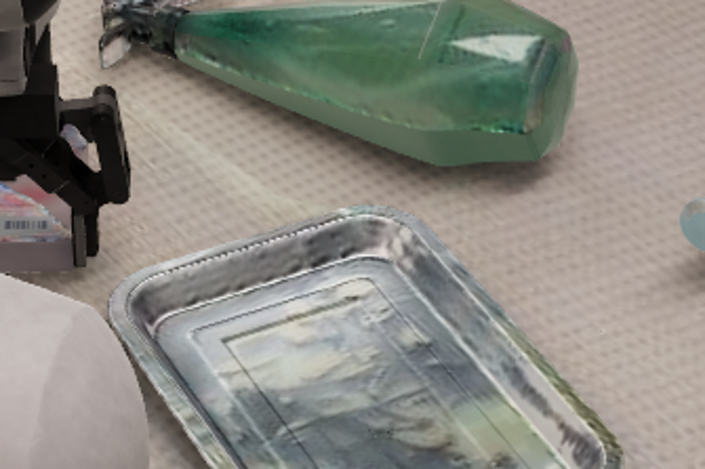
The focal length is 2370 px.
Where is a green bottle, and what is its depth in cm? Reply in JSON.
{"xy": [390, 78], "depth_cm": 131.0}
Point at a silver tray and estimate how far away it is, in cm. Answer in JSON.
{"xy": [289, 398], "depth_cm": 120.1}
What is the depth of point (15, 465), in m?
0.62
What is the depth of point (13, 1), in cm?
100.8
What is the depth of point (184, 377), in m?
1.21
